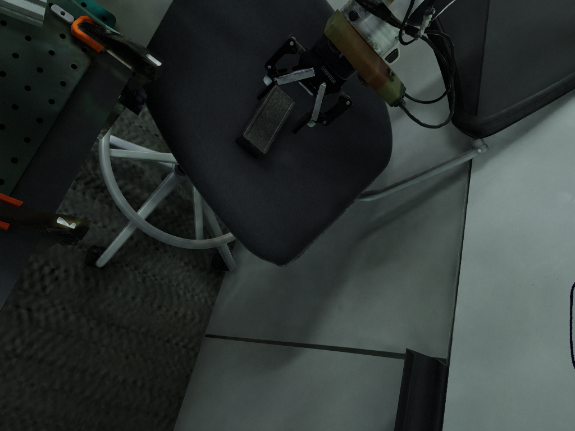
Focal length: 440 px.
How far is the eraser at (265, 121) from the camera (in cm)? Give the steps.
Physical size ≈ 5.4 cm
Opposite edges: (252, 113), (279, 130)
Size in the image = √((279 − 252)² + (130 − 113)²) = 32 px
Distance from the camera = focal length × physical size / size in the image = 440 × 5.4 / 32 = 74.2 cm
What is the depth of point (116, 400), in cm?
122.9
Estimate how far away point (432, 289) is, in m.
0.774
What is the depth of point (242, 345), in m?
1.199
